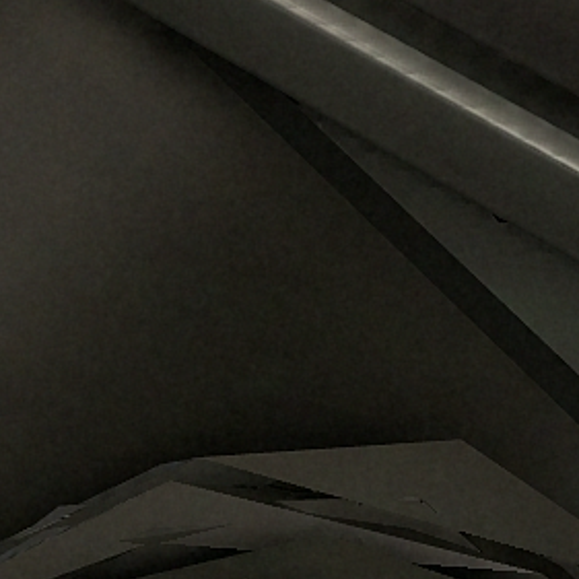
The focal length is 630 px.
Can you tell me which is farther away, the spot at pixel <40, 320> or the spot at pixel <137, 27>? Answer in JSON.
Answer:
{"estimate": "spot at pixel <137, 27>"}
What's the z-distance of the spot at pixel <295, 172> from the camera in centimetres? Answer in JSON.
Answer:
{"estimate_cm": 11}
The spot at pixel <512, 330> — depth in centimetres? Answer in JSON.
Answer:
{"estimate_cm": 9}
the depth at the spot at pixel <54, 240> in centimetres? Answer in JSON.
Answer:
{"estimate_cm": 11}
